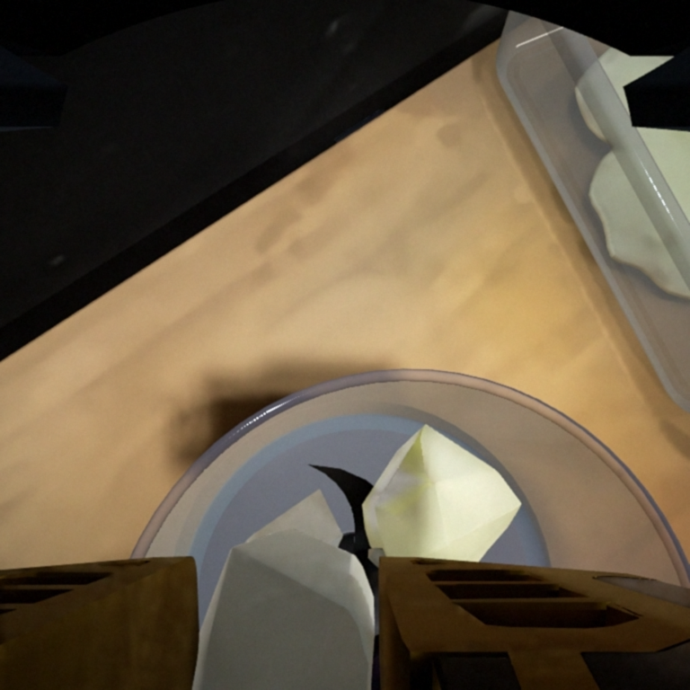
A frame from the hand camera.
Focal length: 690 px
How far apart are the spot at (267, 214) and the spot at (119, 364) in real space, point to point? approximately 67 millimeters
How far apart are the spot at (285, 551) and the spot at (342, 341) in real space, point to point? approximately 120 millimeters
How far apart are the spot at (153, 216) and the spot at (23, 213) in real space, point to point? approximately 52 millimeters
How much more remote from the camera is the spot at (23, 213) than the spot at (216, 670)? approximately 94 millimeters
